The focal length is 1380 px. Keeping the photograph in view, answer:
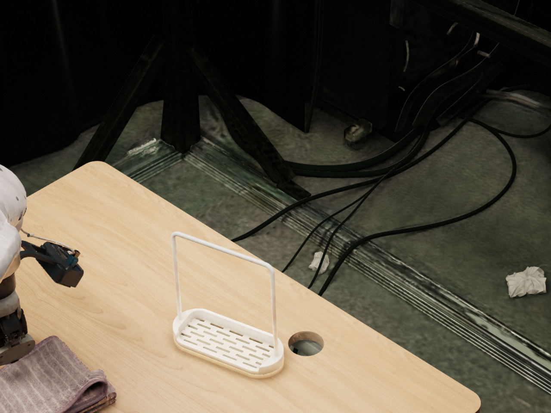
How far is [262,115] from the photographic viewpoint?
3441 millimetres

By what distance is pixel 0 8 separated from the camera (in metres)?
3.089

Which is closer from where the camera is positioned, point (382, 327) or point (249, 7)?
point (382, 327)

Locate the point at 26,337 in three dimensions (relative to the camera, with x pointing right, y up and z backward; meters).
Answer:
(-0.328, -0.173, -1.815)

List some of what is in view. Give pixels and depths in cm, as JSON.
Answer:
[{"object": "crumpled tissue", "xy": [524, 283], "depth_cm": 291.5}, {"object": "white towel rack", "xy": [215, 341], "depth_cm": 190.5}]

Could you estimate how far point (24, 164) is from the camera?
328.6 cm

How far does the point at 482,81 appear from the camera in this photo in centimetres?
341.4

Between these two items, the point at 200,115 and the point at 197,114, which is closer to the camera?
the point at 197,114

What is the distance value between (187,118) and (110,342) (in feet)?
4.454

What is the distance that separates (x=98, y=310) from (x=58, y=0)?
1.404 metres

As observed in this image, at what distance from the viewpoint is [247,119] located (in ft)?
10.273

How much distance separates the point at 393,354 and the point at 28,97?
1589 millimetres

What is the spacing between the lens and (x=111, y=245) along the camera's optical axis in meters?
2.074

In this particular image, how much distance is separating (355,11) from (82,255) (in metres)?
1.315

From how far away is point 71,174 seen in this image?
221.5 cm

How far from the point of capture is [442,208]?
10.337 ft

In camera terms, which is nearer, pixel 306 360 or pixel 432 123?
pixel 306 360

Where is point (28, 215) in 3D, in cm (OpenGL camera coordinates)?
(-38.2, -1.4, -213.2)
